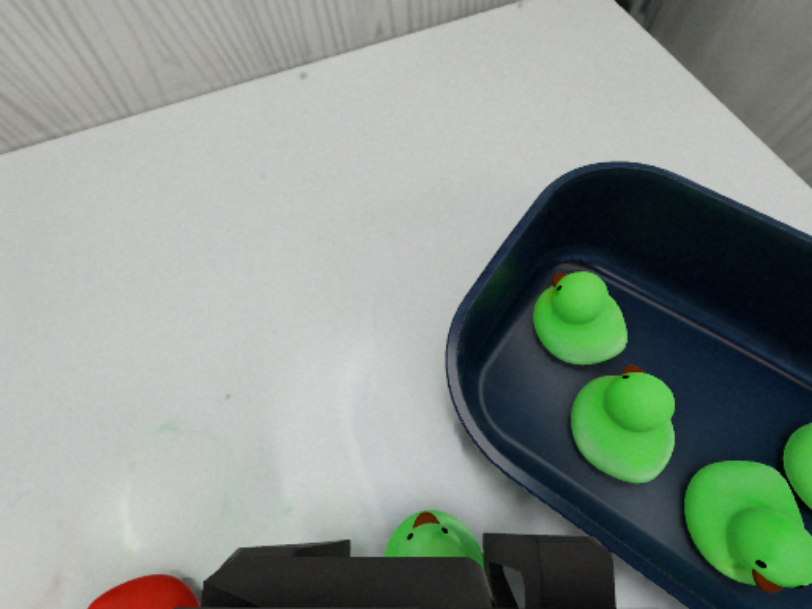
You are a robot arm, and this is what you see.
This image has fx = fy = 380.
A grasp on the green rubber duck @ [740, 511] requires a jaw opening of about 4.7 centimetres.
